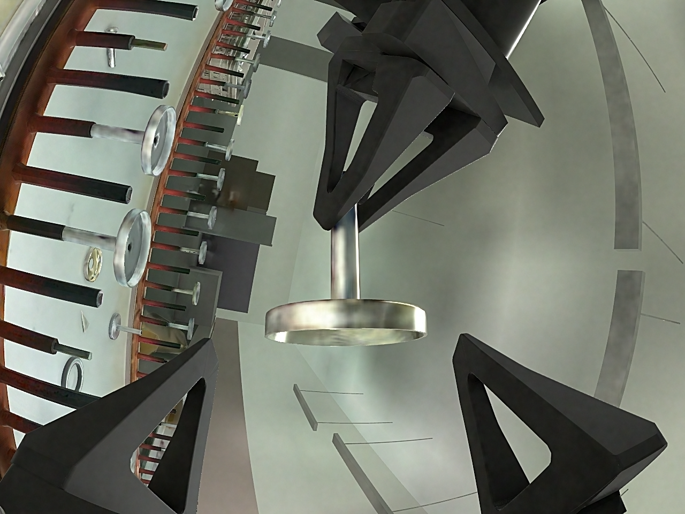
<question>How far into the scene is the peg rack at (41, 83), counting from the camera?</question>
<answer>around 18.6 cm</answer>
<question>Let me know the depth of the small round cap at (94, 251).</question>
<answer>around 48.1 cm</answer>
<question>Find which of pixel (451, 156) and pixel (126, 395) lies farther from the camera.</question>
<answer>pixel (451, 156)</answer>
<question>Depth reading at pixel (208, 343)?</question>
<answer>around 10.4 cm</answer>
<question>Depth of pixel (167, 145) from the viewer?</question>
<answer>around 27.3 cm</answer>
<question>Give me the range from the camera to pixel (375, 206).</question>
<answer>around 14.2 cm</answer>
